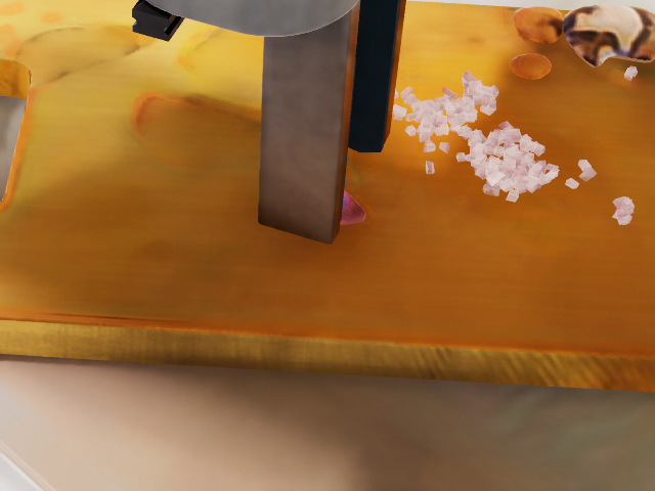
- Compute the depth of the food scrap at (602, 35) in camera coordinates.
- 0.480 meters
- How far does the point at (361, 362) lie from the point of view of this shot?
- 0.408 meters
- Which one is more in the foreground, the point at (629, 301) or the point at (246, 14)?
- the point at (246, 14)
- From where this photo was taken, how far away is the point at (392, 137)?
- 0.453 meters
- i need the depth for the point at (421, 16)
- 0.490 meters
